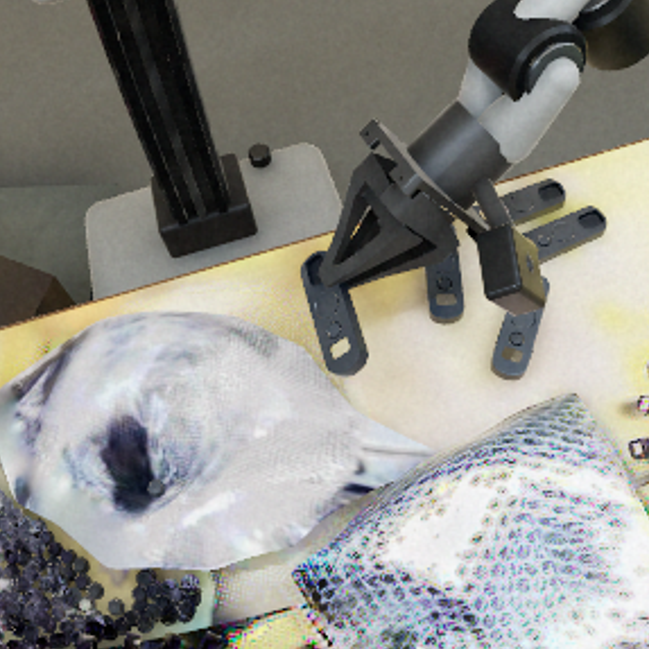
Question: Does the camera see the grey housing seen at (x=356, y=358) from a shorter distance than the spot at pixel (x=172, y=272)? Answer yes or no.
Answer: yes

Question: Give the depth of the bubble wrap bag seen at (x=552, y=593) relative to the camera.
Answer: That's 38 cm.

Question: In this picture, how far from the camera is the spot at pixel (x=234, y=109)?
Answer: About 164 cm from the camera.

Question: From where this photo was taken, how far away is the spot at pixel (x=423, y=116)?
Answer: Looks like 158 cm.

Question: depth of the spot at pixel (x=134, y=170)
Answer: The spot at pixel (x=134, y=170) sits about 158 cm away.

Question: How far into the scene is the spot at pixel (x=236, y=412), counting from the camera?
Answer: Around 49 cm.

